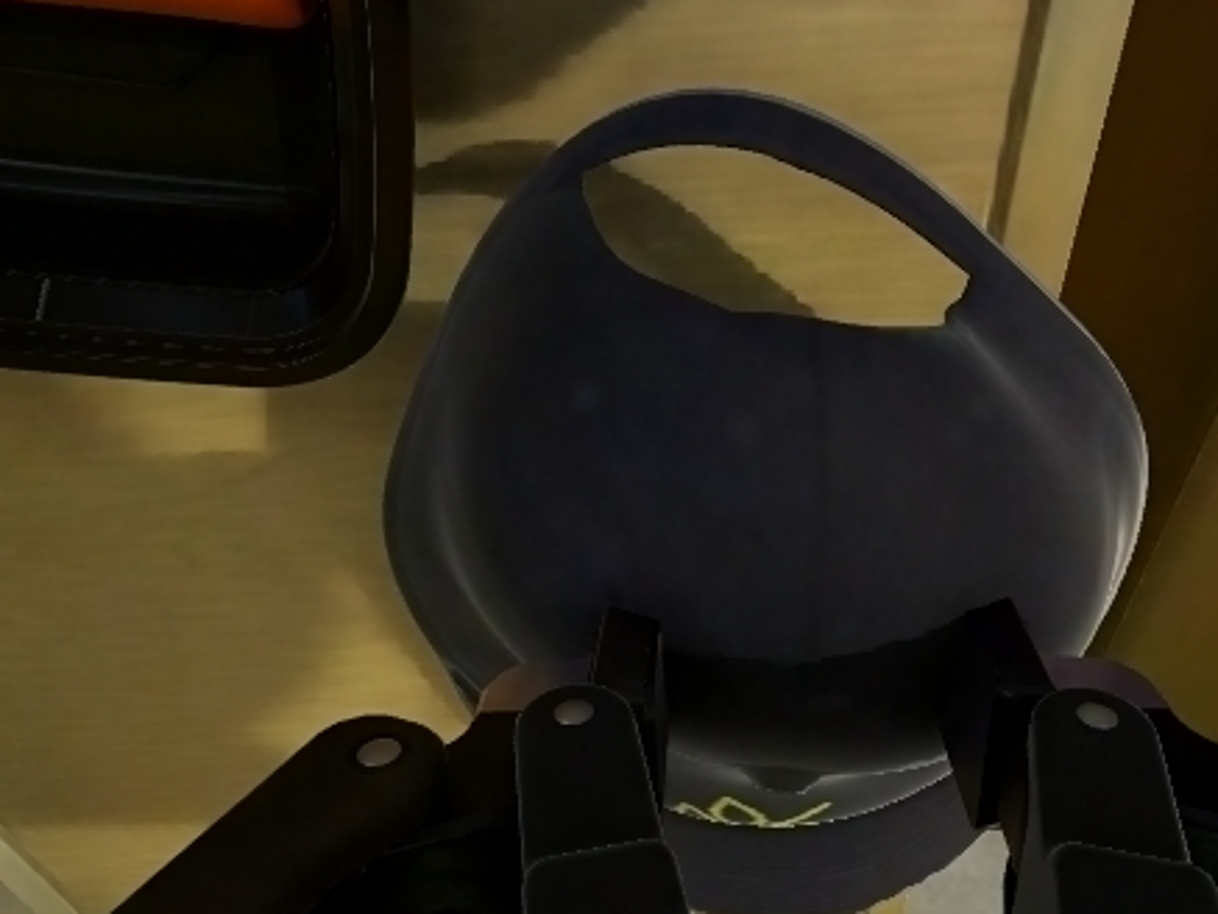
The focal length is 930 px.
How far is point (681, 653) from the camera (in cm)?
11.4
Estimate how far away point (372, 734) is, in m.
0.09
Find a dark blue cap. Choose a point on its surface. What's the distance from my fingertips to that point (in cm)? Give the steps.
Where the fingertips would meet: pixel (794, 590), depth ≈ 14.0 cm
Dark blue cap: pixel (806, 762), depth ≈ 13.5 cm
Ahead = object depth - fingertip depth = 13.5 - 14.0 = -0.5 cm
Right of the fingertips ≈ 0.1 cm
Down from the fingertips ≈ 2.4 cm
Distance = √(ahead² + right² + down²) = √((-0.5)² + 0.1² + 2.4²) = 2.5 cm
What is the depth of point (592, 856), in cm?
7.2
